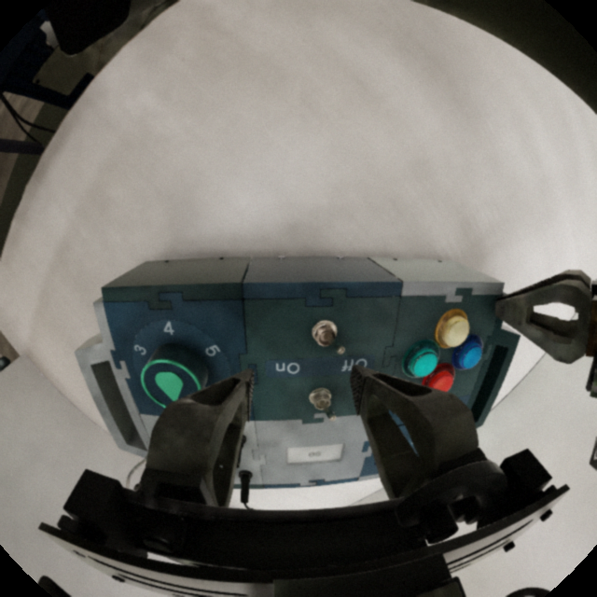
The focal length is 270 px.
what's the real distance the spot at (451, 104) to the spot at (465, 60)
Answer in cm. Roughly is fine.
~8 centimetres
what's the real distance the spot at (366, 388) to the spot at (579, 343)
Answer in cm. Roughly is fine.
~14 centimetres
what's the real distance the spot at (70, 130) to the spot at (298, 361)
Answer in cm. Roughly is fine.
~33 centimetres
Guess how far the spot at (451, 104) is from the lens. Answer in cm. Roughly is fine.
~20 centimetres
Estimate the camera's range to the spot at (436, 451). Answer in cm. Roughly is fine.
~7 centimetres
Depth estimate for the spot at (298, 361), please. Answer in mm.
~174 millimetres
